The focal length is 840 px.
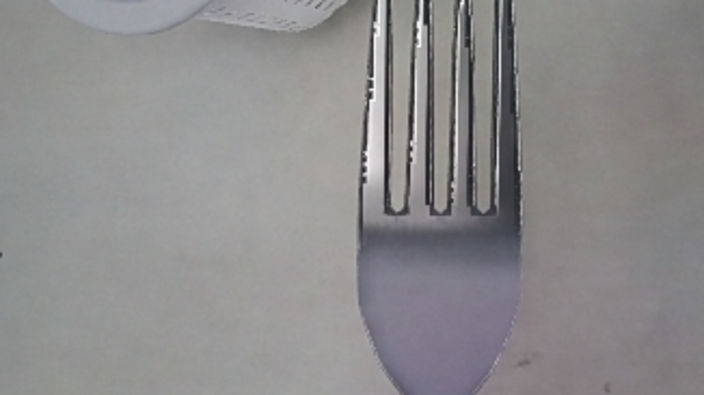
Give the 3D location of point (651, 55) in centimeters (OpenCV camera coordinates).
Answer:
(7.8, -3.8, 21.4)

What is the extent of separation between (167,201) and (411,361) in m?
0.141

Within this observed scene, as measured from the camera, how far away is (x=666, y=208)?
215mm

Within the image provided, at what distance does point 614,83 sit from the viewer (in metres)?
0.216

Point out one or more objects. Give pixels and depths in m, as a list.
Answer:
- metal fork (413, 281): 0.123 m

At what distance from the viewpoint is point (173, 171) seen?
0.793ft

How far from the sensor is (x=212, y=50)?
0.237 m

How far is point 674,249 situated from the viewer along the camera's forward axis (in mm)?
215

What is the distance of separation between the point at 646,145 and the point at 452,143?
0.109 metres

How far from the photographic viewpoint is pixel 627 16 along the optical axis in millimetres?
214

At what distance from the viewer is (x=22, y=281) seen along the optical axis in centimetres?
25.3

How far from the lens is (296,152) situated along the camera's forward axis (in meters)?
0.234

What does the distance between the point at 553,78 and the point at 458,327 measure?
0.389 ft

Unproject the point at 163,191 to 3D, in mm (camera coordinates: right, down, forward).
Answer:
(-52, -2, 243)
